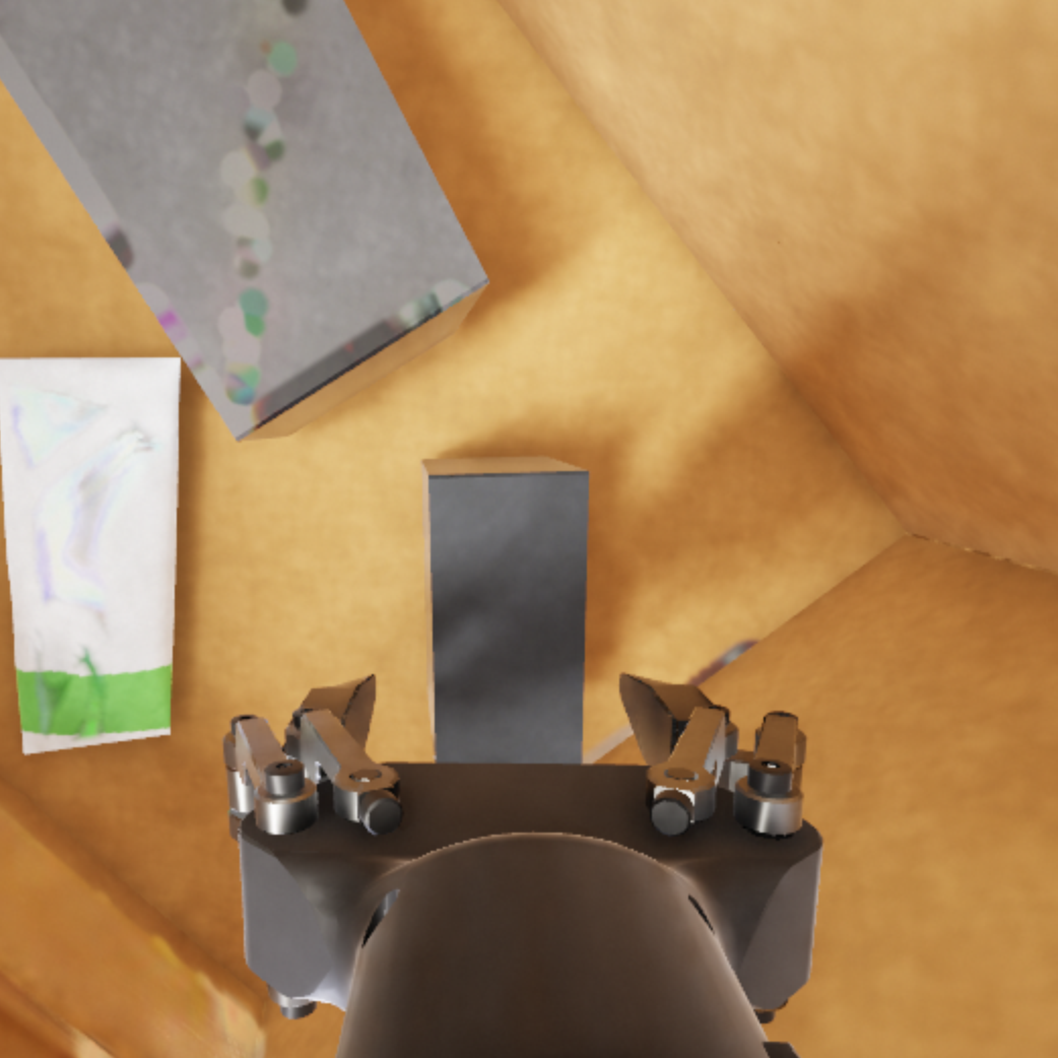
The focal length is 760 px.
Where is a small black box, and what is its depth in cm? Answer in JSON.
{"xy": [504, 663], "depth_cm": 23.0}
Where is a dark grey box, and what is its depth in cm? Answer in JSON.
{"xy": [299, 291], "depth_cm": 17.3}
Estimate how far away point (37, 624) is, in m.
0.263
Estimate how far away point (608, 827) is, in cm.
12.1
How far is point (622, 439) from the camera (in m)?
0.285
